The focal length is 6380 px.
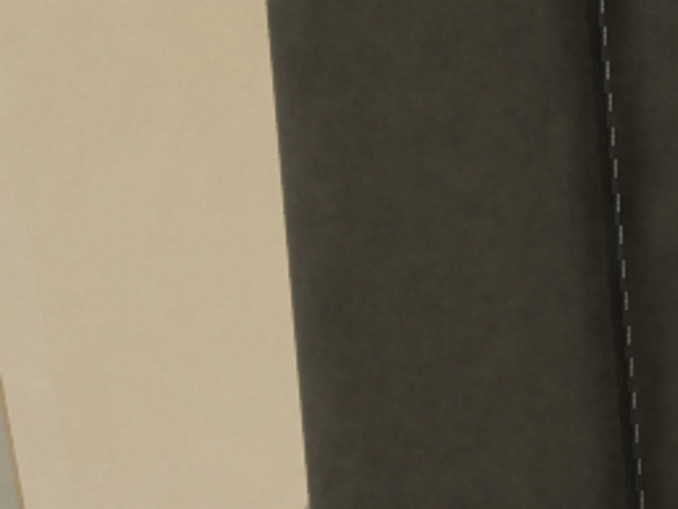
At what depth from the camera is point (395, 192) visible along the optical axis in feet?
5.734

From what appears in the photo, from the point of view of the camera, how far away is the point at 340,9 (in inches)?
68.48

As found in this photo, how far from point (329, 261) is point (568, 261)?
6.5cm

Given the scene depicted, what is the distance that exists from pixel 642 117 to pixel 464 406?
0.094 m

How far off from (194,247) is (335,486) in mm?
752

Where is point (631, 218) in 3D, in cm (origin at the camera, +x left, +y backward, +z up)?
(-8.0, -174.4, 1.0)

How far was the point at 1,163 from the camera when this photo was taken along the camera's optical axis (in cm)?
246.5

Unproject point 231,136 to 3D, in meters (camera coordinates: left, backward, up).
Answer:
(0.042, -2.522, 0.047)

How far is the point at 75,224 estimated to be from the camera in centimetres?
248.3

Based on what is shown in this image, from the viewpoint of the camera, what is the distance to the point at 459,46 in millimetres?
1739

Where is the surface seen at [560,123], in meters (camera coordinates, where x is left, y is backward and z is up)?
(-0.060, -1.741, 0.036)

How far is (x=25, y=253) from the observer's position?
2.471 metres

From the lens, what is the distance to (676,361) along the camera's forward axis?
1750 millimetres

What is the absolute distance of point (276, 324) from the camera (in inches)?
99.73

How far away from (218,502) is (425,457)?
0.762m

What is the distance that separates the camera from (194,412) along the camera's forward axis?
2512mm
